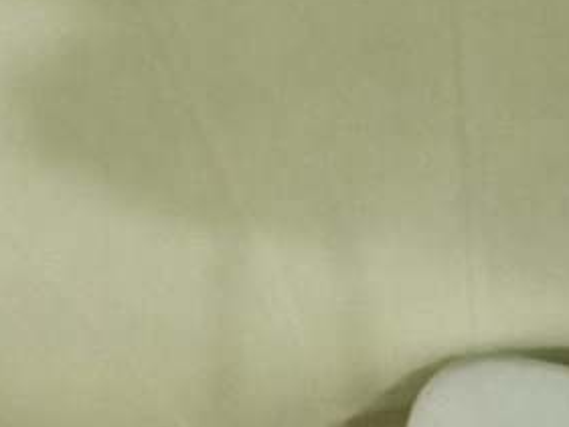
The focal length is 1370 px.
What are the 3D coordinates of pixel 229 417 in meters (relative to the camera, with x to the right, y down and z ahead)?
(-0.030, 0.114, 0.755)

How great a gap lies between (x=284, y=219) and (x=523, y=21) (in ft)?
0.478

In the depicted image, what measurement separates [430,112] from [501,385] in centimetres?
26.3

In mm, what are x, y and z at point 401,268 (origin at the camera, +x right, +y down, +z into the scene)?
(49, 23, 570)

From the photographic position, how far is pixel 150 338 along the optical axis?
622 mm

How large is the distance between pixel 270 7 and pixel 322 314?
0.256 m

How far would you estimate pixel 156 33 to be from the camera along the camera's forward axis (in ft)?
1.269

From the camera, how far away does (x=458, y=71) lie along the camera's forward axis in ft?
1.384

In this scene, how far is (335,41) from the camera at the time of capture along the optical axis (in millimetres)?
399

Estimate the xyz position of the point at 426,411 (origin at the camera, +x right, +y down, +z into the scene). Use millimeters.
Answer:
(70, 98, 672)

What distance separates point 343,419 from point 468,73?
394 millimetres

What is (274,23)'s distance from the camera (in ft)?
1.272

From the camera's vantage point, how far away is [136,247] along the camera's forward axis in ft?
1.720

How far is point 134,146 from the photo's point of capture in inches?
17.64

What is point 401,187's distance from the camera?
1.626 ft

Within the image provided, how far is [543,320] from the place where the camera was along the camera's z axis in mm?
651
